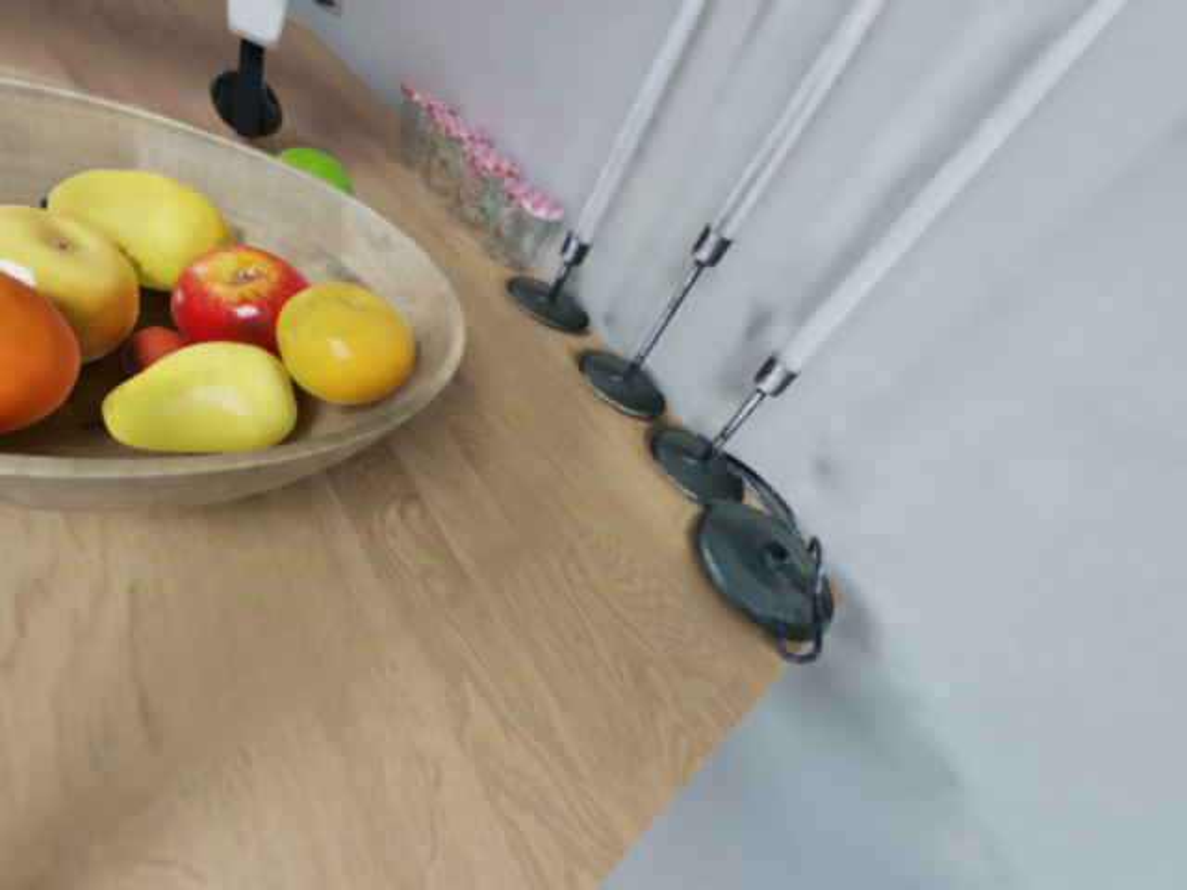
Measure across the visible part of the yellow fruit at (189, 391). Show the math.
Real span ≈ 5.3 cm
Edges: (189, 347), (189, 451)
Apparent span = 451 - 347 = 104 px
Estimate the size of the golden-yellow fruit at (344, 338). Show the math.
Real span ≈ 6.8 cm
Edges: (344, 284), (344, 403)
Apparent span = 403 - 284 = 119 px
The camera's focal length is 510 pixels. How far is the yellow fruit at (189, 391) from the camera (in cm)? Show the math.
Depth = focal length * real span / apparent span = 510 * 5.3 / 104 = 26.0 cm
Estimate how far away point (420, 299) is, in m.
0.354
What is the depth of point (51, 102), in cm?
29.9
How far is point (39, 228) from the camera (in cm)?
24.8
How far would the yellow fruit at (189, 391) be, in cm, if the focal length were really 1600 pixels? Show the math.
Depth = focal length * real span / apparent span = 1600 * 5.3 / 104 = 81.5 cm
